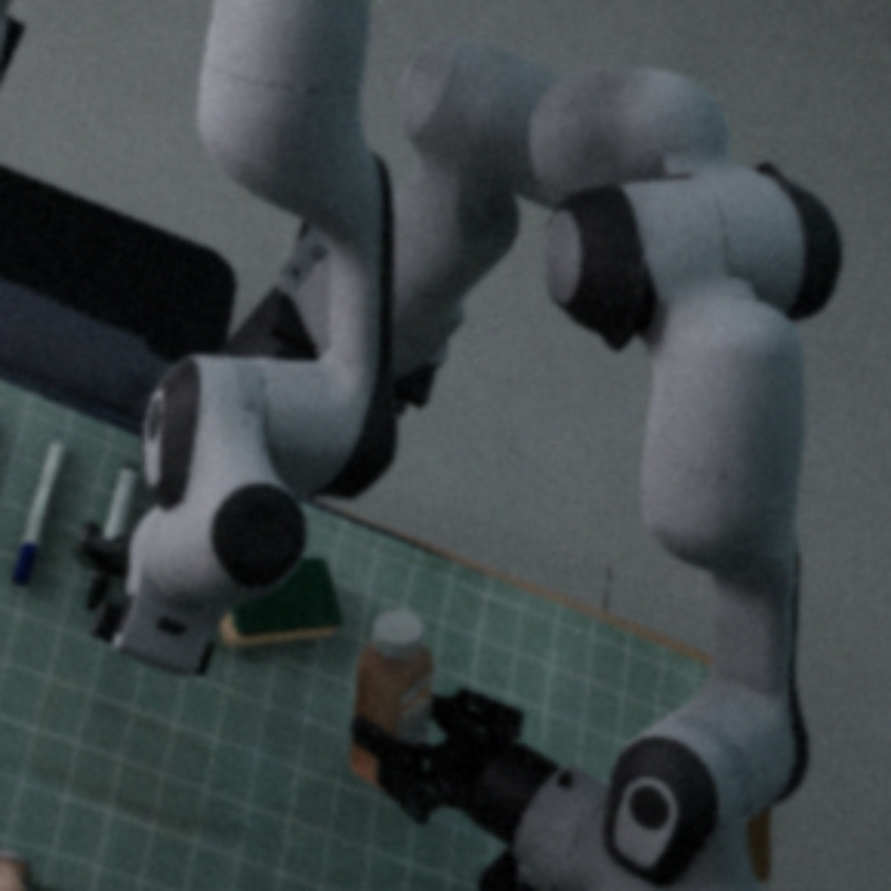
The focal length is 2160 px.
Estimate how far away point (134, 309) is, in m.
2.73
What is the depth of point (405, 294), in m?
2.00
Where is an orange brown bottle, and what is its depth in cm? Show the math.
Location: (390, 692)
Opposite edges: (354, 688), (431, 696)
Span in the image = sqrt((431 - 354)**2 + (696 - 688)**2) = 77 px
True span ~ 6.2 cm
Distance from the camera = focal length * true span / span in the image = 2160 * 6.2 / 77 = 173.9 cm
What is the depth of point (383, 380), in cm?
155.4
